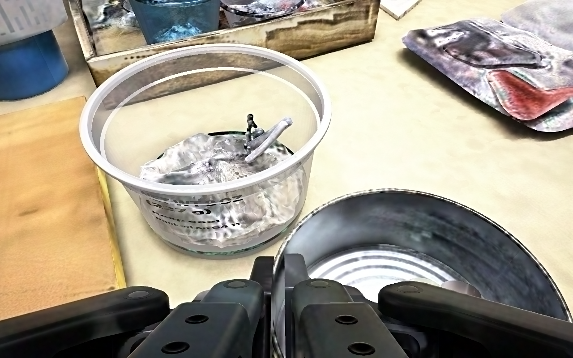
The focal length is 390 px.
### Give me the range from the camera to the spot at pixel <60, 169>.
~22 centimeters

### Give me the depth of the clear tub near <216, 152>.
~22 centimeters

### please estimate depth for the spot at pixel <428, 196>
~14 centimeters

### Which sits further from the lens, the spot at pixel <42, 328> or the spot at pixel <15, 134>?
The spot at pixel <15, 134>

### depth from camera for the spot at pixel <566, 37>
~34 centimeters

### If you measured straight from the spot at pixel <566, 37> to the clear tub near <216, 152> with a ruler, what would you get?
~32 centimeters

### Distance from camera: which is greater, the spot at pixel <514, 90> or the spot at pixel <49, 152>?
The spot at pixel <514, 90>

